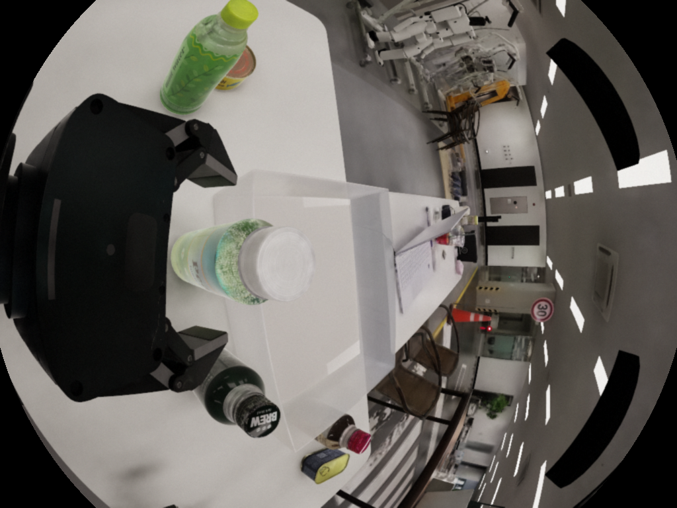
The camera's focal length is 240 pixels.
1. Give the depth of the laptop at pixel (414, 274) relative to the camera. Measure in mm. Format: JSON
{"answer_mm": 924}
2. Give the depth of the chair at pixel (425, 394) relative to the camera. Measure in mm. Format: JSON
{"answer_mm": 1330}
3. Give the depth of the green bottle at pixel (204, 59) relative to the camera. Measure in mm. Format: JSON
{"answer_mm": 134}
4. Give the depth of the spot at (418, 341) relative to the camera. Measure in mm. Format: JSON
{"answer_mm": 1798}
